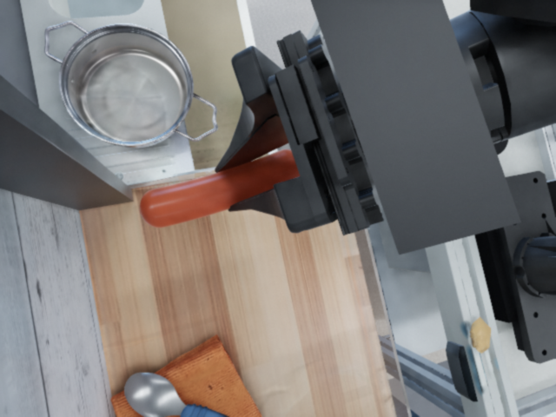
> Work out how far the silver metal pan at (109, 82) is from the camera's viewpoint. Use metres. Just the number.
0.309
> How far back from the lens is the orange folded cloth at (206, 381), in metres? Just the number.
0.315
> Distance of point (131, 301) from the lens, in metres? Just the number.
0.317
